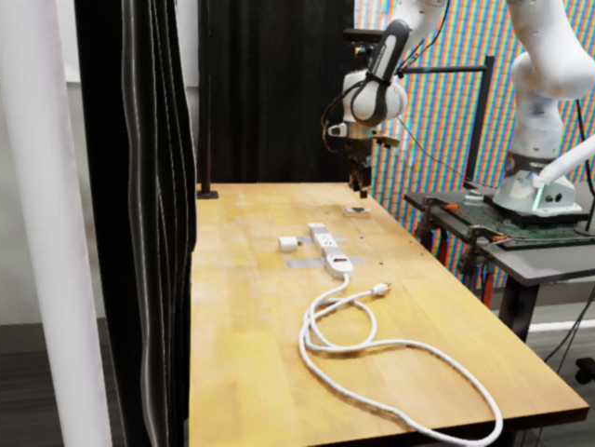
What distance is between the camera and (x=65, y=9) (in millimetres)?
1592

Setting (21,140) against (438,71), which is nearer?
(21,140)

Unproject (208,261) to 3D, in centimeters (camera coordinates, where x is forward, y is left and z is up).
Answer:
(113.9, 20.6, -8.8)

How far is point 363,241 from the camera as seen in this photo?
4.227 feet

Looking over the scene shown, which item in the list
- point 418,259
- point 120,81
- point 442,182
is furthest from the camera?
point 442,182

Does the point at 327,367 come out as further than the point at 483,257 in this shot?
No

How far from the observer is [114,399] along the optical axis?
5.800 feet

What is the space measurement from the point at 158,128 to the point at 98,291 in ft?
4.415

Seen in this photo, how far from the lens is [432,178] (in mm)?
2032

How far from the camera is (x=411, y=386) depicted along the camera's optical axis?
2.473ft

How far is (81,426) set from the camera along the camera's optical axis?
41.8cm

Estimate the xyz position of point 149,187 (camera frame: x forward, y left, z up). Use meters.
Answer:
(0.511, 0.153, 0.037)

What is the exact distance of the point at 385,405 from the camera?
69.2 centimetres

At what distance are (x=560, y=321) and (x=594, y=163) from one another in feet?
2.601

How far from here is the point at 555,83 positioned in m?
1.048

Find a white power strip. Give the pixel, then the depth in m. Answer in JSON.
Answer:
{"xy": [339, 267], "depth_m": 1.073}

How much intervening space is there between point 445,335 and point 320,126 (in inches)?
41.10

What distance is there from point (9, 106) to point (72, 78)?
1.523 m
